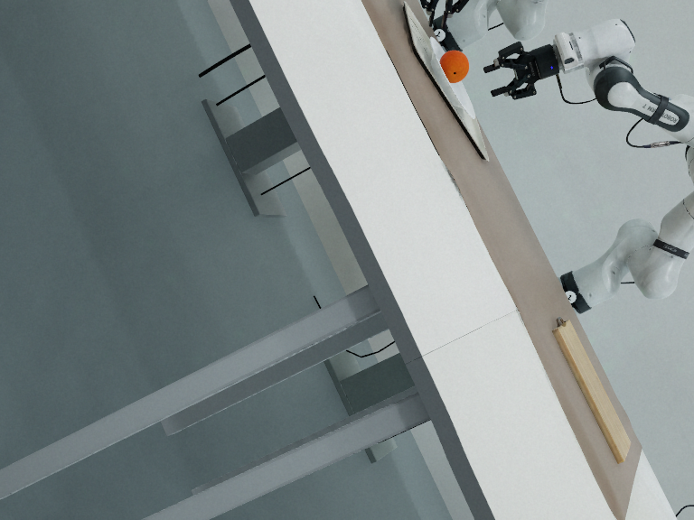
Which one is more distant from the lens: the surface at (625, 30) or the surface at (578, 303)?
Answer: The surface at (578, 303) sits farther back.
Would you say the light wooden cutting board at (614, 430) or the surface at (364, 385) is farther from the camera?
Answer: The surface at (364, 385) is further away.
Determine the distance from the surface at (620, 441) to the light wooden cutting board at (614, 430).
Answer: It's about 0.1 ft.
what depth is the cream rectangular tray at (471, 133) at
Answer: 9.1 ft from the camera.
